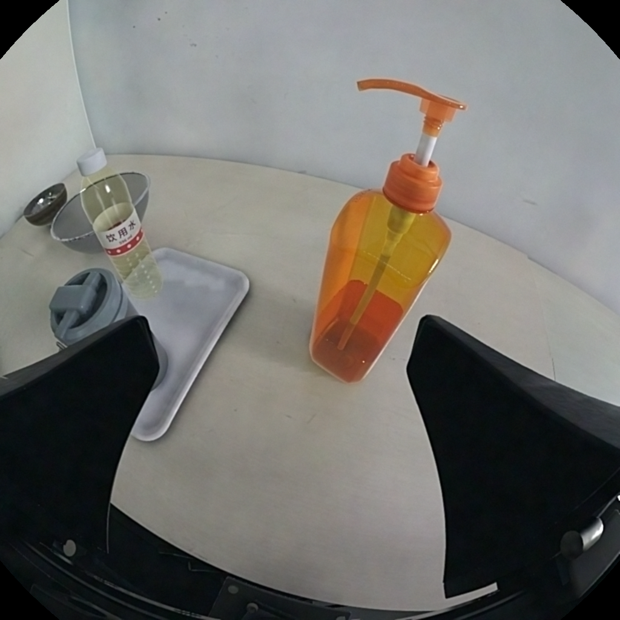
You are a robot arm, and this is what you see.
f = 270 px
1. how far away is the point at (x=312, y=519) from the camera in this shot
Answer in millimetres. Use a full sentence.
The distance between the lens and the point at (x=312, y=519) is 221 mm.
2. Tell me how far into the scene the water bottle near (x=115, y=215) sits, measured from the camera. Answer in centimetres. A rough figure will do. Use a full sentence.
In camera coordinates, the water bottle near (x=115, y=215) has a depth of 23 cm.
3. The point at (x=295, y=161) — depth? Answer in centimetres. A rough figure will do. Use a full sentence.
Looking through the camera, the point at (x=295, y=161) is about 57 cm away.
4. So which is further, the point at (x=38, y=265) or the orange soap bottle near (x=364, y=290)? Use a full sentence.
Between the point at (x=38, y=265) and the orange soap bottle near (x=364, y=290), the greater distance from the camera belongs to the point at (x=38, y=265).
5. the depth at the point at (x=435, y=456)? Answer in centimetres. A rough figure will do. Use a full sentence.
The camera sees the point at (x=435, y=456) at a depth of 6 cm.
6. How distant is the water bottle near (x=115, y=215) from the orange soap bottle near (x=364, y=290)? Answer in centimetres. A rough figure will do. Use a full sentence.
The 3D distance between the orange soap bottle near (x=364, y=290) and the water bottle near (x=115, y=215) comes to 26 cm.
